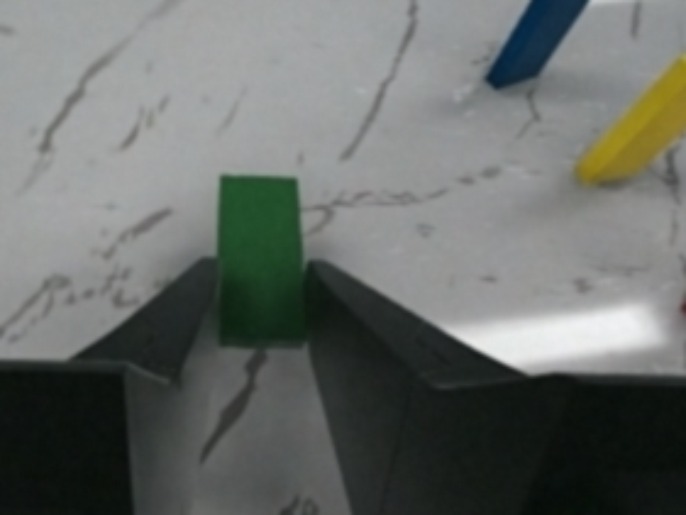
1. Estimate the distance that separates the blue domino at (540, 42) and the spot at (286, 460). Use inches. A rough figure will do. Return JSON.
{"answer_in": 6}
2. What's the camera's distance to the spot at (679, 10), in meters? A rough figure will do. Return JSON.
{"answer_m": 0.25}
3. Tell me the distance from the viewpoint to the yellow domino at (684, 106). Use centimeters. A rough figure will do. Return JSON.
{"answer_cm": 16}
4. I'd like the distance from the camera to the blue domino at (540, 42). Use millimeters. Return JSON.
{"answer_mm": 191}
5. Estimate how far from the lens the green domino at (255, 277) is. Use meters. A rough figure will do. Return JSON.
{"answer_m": 0.11}
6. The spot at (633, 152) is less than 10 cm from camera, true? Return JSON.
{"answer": false}
